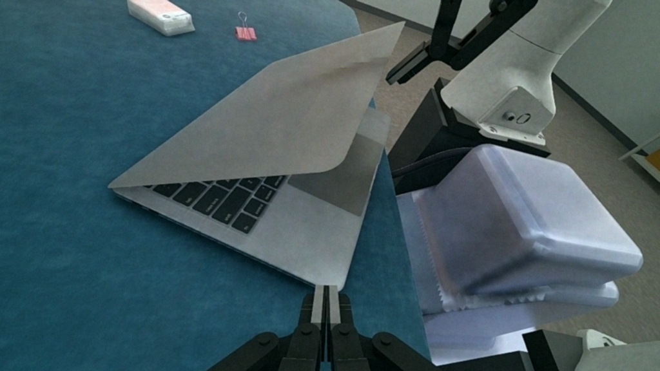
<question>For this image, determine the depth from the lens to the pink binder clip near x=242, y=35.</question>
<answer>45.5 centimeters from the camera.</answer>
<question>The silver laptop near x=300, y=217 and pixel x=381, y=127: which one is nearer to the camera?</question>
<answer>the silver laptop near x=300, y=217</answer>
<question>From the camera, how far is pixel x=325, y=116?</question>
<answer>That's 16.9 centimeters.</answer>
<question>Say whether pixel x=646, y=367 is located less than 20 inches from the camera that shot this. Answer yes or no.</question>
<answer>Yes.</answer>
